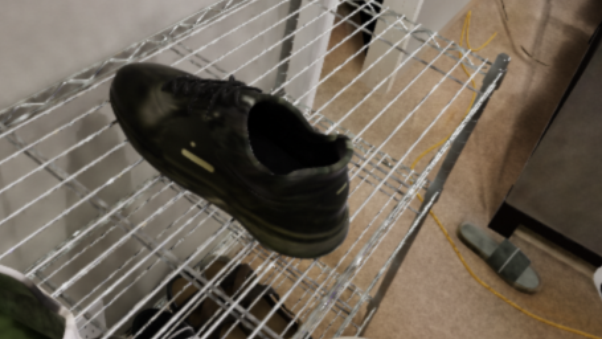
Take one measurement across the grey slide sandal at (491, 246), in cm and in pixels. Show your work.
True size ≈ 29.3 cm
Endpoints: (463, 221), (539, 290)
Size in the image = √((539 - 463)² + (290 - 221)²) = 103 px
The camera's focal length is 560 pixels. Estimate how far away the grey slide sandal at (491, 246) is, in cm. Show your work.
Distance from the camera = focal length · true size / size in the image = 560 · 29.3 / 103 = 159.3 cm
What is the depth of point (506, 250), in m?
1.661
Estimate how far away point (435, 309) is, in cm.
155.2
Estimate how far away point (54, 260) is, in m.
0.819
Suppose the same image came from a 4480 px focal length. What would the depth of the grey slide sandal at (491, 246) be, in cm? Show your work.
Distance from the camera = focal length · true size / size in the image = 4480 · 29.3 / 103 = 1274.4 cm
